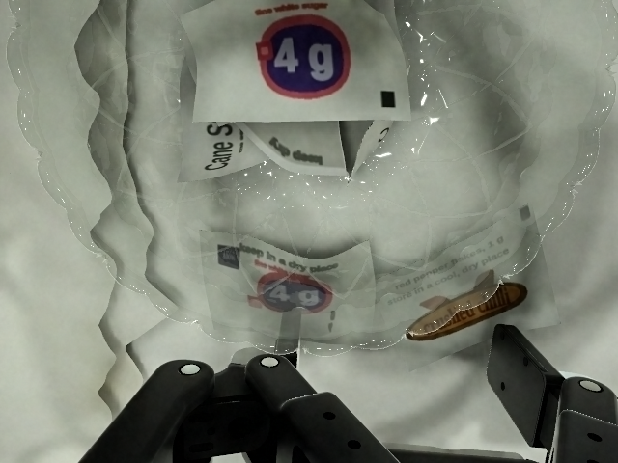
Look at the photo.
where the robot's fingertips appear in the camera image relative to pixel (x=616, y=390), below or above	above
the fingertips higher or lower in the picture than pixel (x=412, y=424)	higher
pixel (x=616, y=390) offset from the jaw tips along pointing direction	0.006 metres
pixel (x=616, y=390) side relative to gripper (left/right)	right
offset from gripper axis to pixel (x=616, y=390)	right by 0.087 metres; down by 0.025 metres
